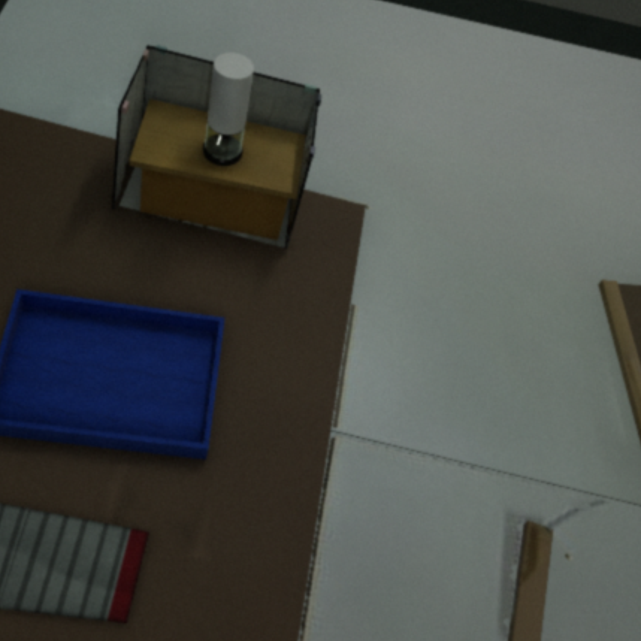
what is distance of the striped cloth at (53, 568) to the camera
[1] 2.31m
[2] 1.17m
2

what is distance of the white cylinder at (230, 88) to the camera
[1] 1.27m
[2] 0.16m
[3] 0.32m
[4] 0.64m
1

what is distance of the grid-patterned enclosure at (274, 165) to the camera
[1] 2.53m
[2] 8.01m
[3] 1.42m
[4] 4.50m
3

what is distance of the wooden box at (169, 202) to the camera
[1] 6.87m
[2] 3.17m
[3] 1.46m
3

what is distance of pixel (444, 489) to the camera
[1] 1.34m
[2] 0.86m
1

what is distance of pixel (356, 374) to the camera
[1] 2.93m
[2] 1.41m
[3] 0.33m
[4] 0.68m
2

Identify whichever of pixel (248, 590) and pixel (558, 112) lies farther from the camera.
[1] pixel (558, 112)
[2] pixel (248, 590)
1

